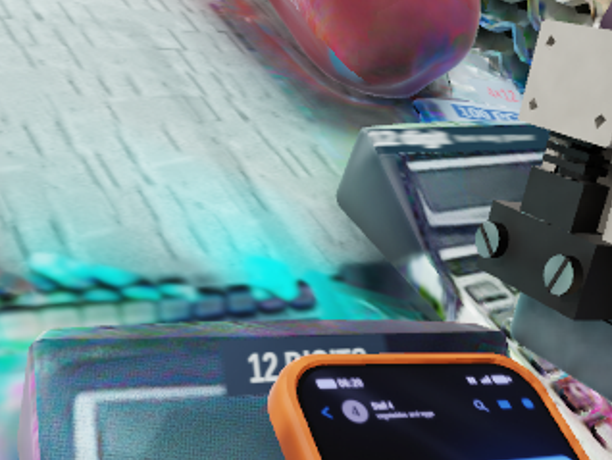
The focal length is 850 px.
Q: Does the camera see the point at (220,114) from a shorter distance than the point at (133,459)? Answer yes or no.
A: no
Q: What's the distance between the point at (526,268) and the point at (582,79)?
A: 1.2 inches
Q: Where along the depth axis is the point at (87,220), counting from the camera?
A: 12.9 inches
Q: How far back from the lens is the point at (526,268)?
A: 5.3 inches
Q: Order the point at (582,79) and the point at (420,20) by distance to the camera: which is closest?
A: the point at (582,79)
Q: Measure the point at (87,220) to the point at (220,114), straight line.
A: 4.8 inches
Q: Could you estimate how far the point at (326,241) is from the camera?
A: 14.4 inches
